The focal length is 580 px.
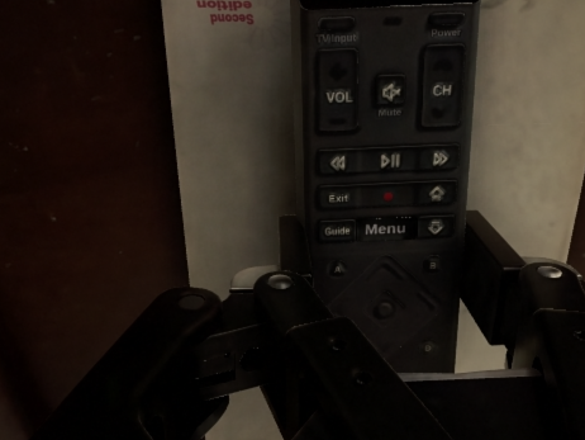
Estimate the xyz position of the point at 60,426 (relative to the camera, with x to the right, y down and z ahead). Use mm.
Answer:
(-34, 30, 82)

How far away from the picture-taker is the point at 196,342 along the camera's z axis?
0.354 ft

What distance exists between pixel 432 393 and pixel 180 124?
4.21 inches

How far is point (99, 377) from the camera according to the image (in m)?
0.093

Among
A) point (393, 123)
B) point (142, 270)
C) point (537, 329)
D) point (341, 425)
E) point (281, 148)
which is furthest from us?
point (142, 270)

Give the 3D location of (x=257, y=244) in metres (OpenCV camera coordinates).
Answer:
(-0.011, 0.008, 0.182)

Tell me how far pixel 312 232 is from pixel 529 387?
0.233ft

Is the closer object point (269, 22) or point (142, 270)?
point (269, 22)

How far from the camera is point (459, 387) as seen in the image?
94 mm

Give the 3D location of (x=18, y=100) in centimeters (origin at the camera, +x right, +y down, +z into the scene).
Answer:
(-8.0, -3.5, 16.9)

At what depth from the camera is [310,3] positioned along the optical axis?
135mm

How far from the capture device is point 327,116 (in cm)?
14.1

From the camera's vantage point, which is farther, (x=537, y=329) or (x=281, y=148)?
(x=281, y=148)

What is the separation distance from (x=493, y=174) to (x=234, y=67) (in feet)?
0.275

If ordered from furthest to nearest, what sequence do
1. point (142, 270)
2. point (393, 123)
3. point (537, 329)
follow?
point (142, 270) > point (393, 123) > point (537, 329)

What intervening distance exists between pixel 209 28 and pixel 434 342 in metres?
0.107

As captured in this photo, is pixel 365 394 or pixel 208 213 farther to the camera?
pixel 208 213

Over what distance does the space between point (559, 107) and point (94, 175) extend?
0.141 metres

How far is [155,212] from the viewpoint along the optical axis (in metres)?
0.185

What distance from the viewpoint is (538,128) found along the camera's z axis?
17.3 centimetres

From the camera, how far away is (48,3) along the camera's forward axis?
0.160 m

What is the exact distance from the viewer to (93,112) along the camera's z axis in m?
0.172
